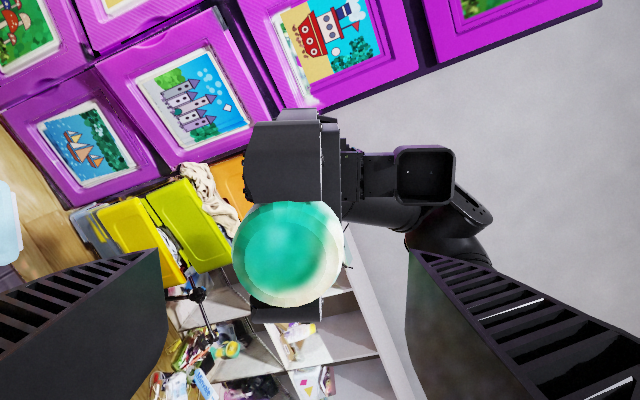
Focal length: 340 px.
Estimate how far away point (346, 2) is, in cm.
81.9
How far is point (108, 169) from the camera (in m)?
1.085
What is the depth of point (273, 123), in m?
0.143
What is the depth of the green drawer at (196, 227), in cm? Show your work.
True span ≈ 31.3 cm
Endpoints: (167, 185), (222, 266)
Span in pixels = √((222 - 167)² + (266 - 185)²) = 98 px
Depth = focal length · true span / span in pixels = 340 · 31.3 / 98 = 108.6 cm
